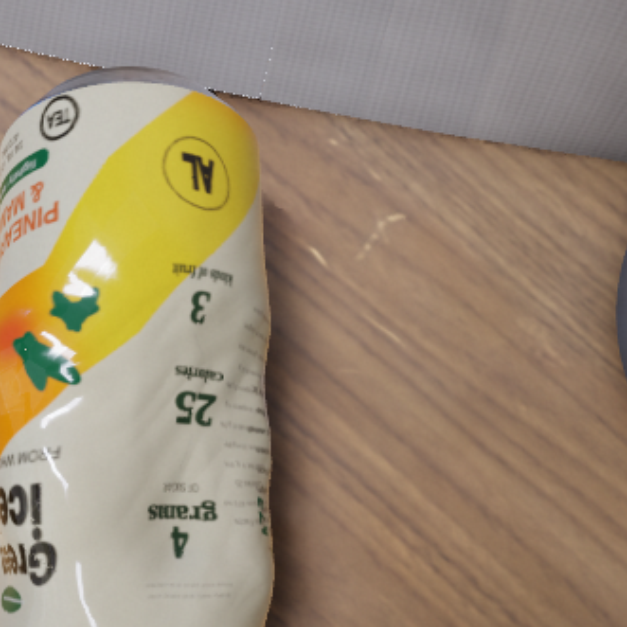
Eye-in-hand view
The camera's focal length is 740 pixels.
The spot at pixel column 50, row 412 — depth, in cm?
14.3 centimeters
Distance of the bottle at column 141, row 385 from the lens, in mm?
151 millimeters
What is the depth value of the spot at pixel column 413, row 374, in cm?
22.9 centimeters
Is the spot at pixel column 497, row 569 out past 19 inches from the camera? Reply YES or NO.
NO
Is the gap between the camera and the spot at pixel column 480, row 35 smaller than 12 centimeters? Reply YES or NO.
NO
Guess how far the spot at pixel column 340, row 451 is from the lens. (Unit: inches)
8.6 inches
